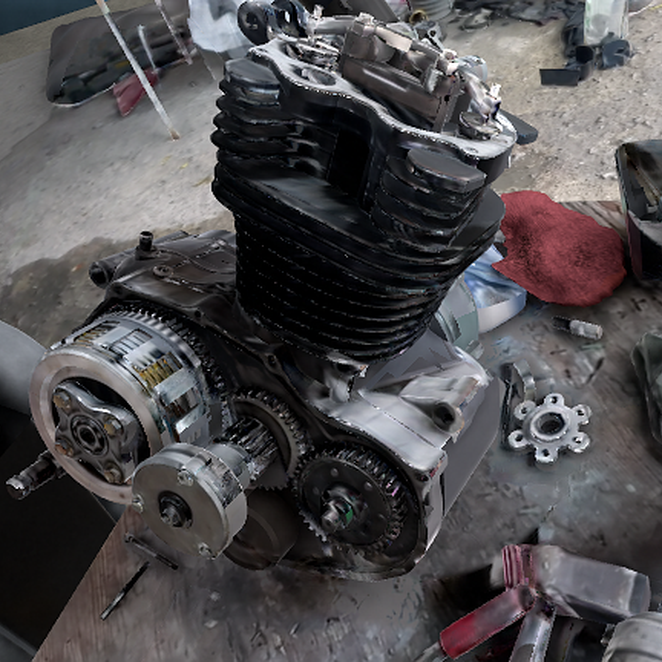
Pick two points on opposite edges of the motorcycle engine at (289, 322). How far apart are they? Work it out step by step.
Physical size ≈ 32.7 cm
Opposite edges: (213, 559), (386, 23)
Size in pixels = √((386 - 213)² + (559 - 23)²) = 563 px
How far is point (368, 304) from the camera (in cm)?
44.2
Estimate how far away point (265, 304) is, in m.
0.465
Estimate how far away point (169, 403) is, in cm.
47.4
